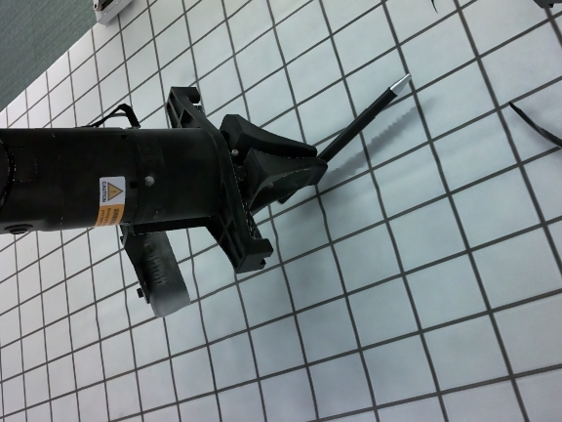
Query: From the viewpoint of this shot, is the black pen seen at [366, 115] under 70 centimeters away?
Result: Yes.
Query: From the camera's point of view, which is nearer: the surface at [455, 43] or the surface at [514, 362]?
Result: surface at [514, 362]
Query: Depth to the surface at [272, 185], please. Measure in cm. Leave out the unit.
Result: 38.4
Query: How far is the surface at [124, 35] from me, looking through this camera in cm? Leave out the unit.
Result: 61.0
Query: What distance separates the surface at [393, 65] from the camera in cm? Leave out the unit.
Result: 40.0
